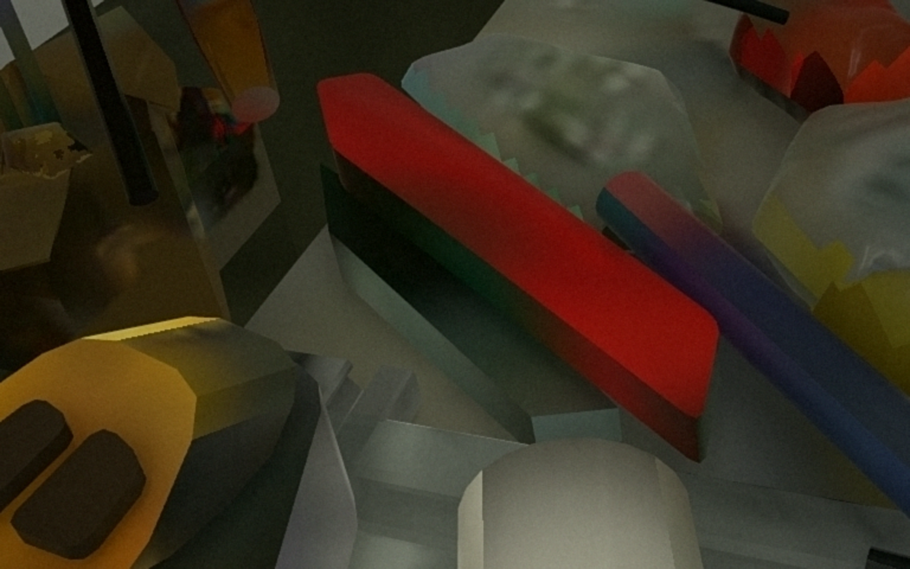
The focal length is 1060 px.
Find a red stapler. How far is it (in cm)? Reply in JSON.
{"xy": [408, 235], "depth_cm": 24.8}
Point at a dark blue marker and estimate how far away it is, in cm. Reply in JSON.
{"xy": [883, 442], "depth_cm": 17.6}
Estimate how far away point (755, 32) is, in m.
0.302
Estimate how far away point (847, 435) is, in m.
0.181
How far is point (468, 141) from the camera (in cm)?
27.0
